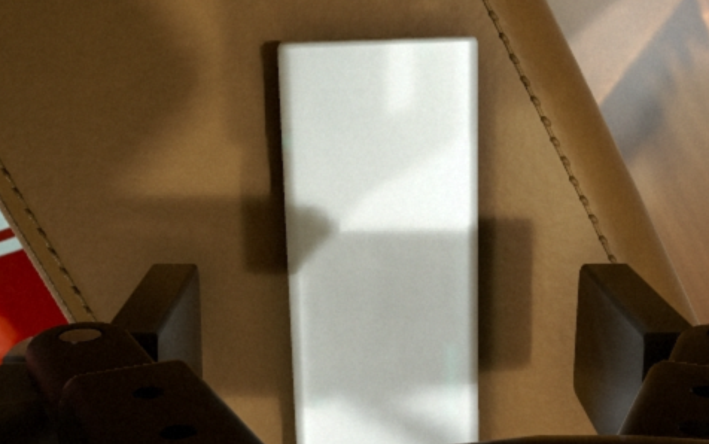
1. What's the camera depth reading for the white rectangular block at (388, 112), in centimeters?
16.9 cm, roughly.
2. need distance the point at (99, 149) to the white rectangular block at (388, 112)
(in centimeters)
The distance is about 5.1 cm.
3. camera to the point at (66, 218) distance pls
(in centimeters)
It's 18.3 cm away.
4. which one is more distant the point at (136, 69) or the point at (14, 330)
The farther one is the point at (14, 330).
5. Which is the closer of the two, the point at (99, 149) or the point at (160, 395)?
The point at (160, 395) is nearer the lens.
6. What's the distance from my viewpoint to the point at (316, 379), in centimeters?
Looks like 18.0 cm.
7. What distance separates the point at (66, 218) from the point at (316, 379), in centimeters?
Just about 5.2 cm.
